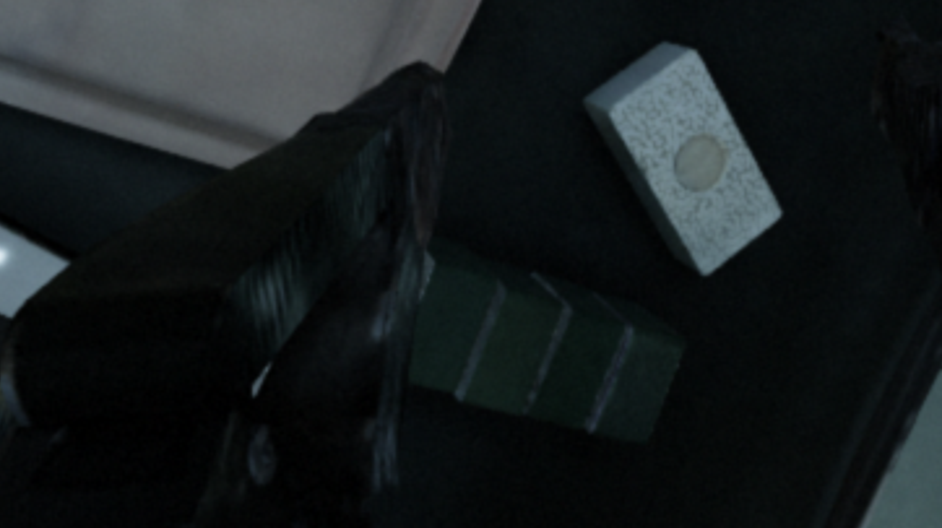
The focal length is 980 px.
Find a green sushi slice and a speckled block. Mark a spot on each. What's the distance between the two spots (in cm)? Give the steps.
Green sushi slice: at (636, 370), depth ~ 31.0 cm
Speckled block: at (727, 211), depth ~ 33.1 cm
Offset in the image plane ~ 5.8 cm
Depth offset = 33.1 - 31.0 = 2.1 cm
Straight-line distance = sqrt(offset in the image plane**2 + depth offset**2) = sqrt(5.8**2 + 2.1**2) = 6.2 cm
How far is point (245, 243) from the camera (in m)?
0.095
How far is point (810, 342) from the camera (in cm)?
38.4
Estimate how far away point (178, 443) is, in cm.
8.1
